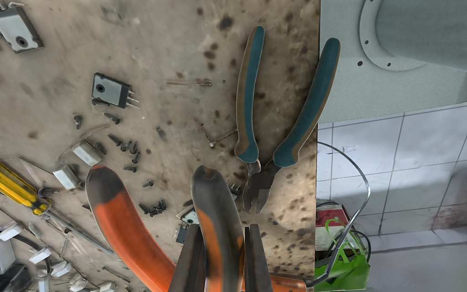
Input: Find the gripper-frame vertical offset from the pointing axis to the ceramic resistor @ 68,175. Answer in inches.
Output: 0.7 in down
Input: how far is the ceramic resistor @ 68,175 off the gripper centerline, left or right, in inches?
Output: 6.1 in left
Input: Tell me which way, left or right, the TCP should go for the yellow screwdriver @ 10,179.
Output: left
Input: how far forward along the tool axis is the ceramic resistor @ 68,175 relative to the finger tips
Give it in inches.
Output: roughly 4.2 in
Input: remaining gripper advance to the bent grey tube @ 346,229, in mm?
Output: roughly 200 mm
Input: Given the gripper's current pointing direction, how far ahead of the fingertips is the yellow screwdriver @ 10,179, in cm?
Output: roughly 10.5 cm
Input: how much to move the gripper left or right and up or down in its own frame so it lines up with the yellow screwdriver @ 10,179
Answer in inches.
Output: 8.4 in left, 0.8 in down
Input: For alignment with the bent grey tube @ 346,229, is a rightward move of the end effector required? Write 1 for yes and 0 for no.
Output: 1
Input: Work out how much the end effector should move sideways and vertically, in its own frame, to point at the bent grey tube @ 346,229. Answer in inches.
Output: 7.3 in right, 6.6 in down
